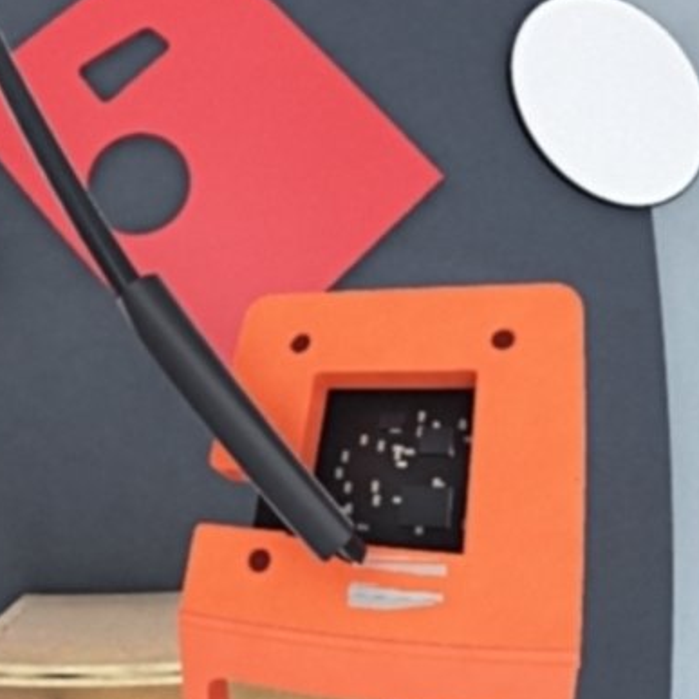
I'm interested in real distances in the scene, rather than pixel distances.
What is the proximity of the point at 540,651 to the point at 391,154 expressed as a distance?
21.8cm

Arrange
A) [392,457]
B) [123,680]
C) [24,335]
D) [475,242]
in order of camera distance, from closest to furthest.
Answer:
[392,457], [123,680], [24,335], [475,242]

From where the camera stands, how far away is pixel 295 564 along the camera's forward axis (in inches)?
2.89

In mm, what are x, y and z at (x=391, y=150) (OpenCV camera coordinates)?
(15, -75, 253)

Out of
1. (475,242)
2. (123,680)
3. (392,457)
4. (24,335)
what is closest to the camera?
(392,457)

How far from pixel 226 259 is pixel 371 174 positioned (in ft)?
0.204

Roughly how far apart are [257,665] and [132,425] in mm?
173

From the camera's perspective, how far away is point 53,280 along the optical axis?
22.9 centimetres

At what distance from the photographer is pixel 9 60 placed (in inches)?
2.77

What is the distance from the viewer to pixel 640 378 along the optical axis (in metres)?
0.272

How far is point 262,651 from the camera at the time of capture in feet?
0.231

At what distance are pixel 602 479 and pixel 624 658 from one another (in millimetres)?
83

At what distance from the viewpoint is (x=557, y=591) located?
0.208 feet

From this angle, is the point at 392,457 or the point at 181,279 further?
the point at 181,279

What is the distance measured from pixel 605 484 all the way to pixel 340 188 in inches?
6.23

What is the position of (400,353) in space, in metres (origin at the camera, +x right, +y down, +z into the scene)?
(0.006, 0.000, 0.082)

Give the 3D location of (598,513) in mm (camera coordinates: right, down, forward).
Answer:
(100, 68, 264)

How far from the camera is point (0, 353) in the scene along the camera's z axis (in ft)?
0.732

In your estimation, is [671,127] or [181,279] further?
[671,127]

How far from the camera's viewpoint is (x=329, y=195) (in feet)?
0.811

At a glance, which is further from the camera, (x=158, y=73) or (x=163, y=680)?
(x=158, y=73)

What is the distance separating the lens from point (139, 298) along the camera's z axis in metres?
0.066

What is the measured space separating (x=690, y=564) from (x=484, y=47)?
0.246 m
